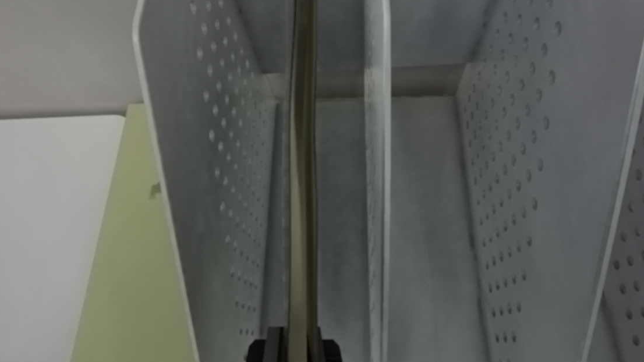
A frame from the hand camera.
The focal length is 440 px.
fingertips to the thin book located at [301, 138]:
88 mm
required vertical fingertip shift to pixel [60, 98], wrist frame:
up by 101 mm
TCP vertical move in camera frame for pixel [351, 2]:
up
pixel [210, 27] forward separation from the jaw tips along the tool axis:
75 mm
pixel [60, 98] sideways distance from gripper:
left by 237 mm
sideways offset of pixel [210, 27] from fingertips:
left by 44 mm
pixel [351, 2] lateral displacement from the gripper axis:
right by 36 mm
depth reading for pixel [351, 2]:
277 mm
